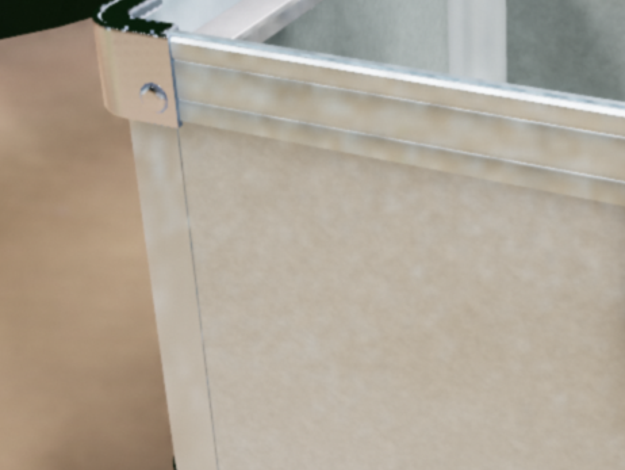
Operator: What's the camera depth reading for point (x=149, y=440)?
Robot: 14.9 in
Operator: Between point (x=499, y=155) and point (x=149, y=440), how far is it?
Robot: 6.3 in
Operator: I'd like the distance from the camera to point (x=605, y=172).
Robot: 9.5 in
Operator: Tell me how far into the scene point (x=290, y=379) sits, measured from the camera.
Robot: 11.8 in
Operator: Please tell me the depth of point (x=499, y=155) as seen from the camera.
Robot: 9.8 in
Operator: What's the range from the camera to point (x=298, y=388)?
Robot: 11.8 in
